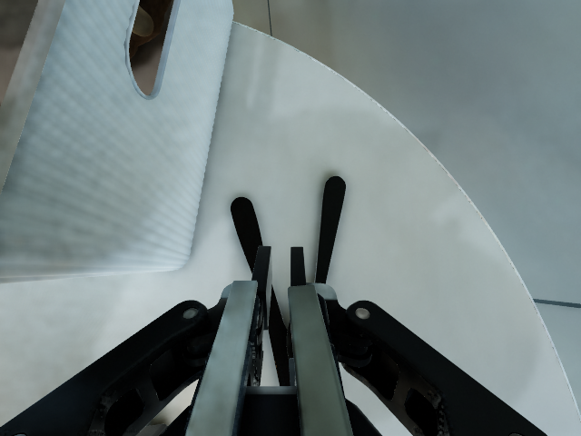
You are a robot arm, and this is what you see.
Assess if the surface at (84, 157) is at a larger distance from the camera than the black plastic knife @ (251, 246).
A) Yes
B) No
B
Distance of the surface at (191, 23) from the lens?
A) 347 millimeters
B) 173 millimeters
B
What's the distance from my viewpoint to the black plastic spoon @ (332, 194)?
A) 223 millimeters
B) 620 millimeters
C) 372 millimeters
A
The surface at (10, 375) nearer to the lens than the surface at (441, 84)?
A) Yes
B) No
A
What's the camera's distance to the surface at (66, 80)?
A) 85 millimeters
B) 47 millimeters
A
